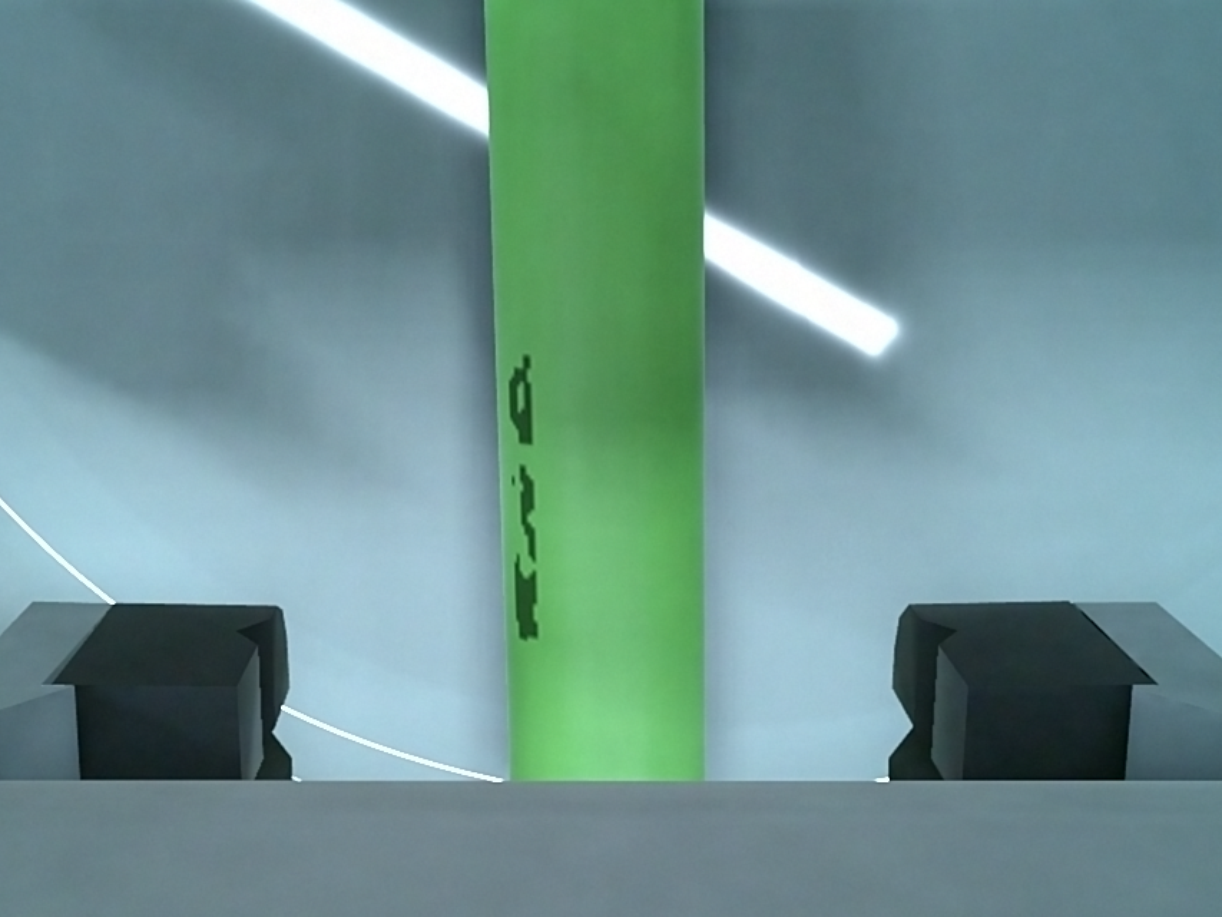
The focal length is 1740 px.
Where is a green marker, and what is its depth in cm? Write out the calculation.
Pixel: (636, 487)
Endpoints: (497, 391), (704, 389)
Size in pixels = sqrt((704 - 497)^2 + (391 - 389)^2) = 207 px
True size ≈ 1.5 cm
Distance = focal length * true size / size in pixels = 1740 * 1.5 / 207 = 12.6 cm
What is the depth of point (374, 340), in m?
0.144
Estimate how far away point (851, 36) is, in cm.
13.5
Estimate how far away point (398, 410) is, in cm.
14.6
